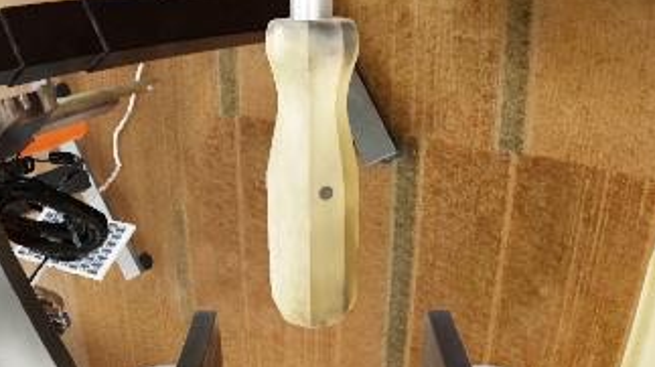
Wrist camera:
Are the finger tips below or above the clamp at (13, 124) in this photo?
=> below
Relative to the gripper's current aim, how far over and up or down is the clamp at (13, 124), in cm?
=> 22 cm to the left, 2 cm up
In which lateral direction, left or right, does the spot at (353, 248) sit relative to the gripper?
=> right
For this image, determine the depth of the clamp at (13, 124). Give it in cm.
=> 37 cm
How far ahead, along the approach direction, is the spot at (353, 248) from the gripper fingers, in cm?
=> 6 cm
